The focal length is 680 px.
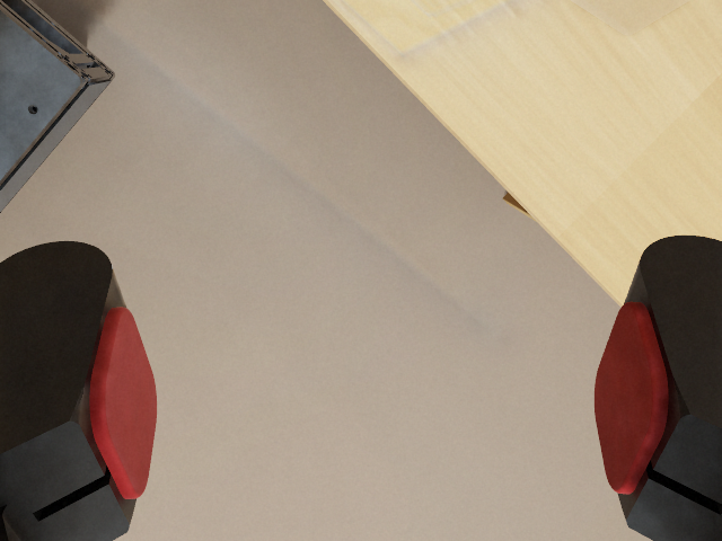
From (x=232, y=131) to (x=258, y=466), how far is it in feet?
2.19

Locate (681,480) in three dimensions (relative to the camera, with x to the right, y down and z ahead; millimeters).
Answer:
(56, 37, 117)

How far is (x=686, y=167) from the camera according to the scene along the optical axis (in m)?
0.48

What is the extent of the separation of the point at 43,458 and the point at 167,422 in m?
1.27

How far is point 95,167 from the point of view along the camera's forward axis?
3.744ft

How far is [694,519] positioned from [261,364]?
121.0cm

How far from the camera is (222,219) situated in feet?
3.94

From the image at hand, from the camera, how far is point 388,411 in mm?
1369

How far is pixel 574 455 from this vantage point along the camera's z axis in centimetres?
146.9

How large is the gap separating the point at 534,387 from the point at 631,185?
0.98 meters

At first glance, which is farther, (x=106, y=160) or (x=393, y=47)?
(x=106, y=160)

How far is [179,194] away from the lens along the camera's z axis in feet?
3.85

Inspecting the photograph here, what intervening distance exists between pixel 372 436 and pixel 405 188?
51.5 cm

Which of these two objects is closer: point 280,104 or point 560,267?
point 280,104

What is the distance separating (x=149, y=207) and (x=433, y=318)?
1.861 ft

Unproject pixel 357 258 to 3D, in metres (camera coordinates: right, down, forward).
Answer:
(-0.007, -0.022, 1.258)

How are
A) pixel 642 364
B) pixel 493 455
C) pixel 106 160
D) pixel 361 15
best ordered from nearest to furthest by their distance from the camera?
pixel 642 364
pixel 361 15
pixel 106 160
pixel 493 455

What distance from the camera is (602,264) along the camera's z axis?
494 mm

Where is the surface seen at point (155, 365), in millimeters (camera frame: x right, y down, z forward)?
(-386, 179, 1266)

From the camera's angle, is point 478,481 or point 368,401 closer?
point 368,401

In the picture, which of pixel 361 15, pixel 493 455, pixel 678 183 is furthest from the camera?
pixel 493 455

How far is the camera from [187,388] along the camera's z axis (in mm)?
1290

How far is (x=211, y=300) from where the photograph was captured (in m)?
1.24
